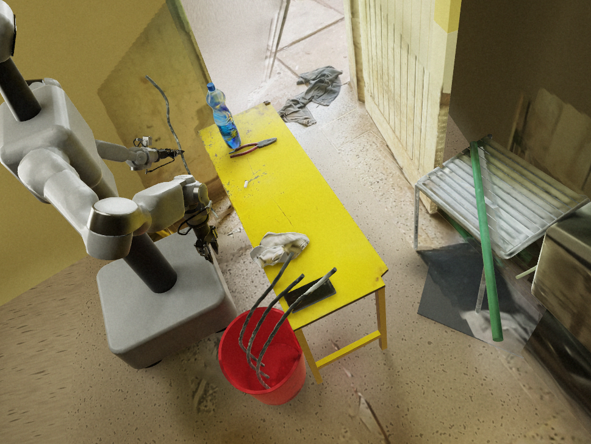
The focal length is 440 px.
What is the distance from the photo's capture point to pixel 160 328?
5.868 feet

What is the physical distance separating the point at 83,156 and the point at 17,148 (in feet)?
0.519

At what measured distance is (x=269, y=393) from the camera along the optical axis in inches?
60.03

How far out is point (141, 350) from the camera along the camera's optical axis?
180.4 cm

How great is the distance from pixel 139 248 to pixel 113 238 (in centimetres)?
79.5

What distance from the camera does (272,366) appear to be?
1861 mm

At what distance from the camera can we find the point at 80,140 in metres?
1.234

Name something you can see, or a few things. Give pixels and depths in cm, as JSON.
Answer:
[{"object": "long grey rod", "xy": [269, 291], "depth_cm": 146.6}, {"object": "rag", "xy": [275, 253], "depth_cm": 148.8}, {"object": "blue water bottle", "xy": [230, 132], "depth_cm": 185.2}, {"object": "green pipe", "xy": [480, 208], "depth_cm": 156.5}, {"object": "pliers", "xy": [258, 144], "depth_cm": 190.1}]

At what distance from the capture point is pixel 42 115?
1190mm

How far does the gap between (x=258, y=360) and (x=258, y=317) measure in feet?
0.859

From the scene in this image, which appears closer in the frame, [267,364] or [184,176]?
[184,176]

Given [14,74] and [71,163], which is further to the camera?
[71,163]

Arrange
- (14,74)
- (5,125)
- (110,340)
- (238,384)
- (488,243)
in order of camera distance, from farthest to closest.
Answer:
(110,340) > (238,384) > (488,243) > (5,125) > (14,74)

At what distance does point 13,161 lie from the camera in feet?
3.745

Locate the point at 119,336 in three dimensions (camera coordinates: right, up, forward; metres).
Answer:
(-0.719, -0.469, 1.799)

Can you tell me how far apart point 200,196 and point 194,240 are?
83.8cm

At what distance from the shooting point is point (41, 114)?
3.912 feet

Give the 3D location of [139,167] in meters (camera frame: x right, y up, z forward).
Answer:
(-0.709, 0.247, 2.004)
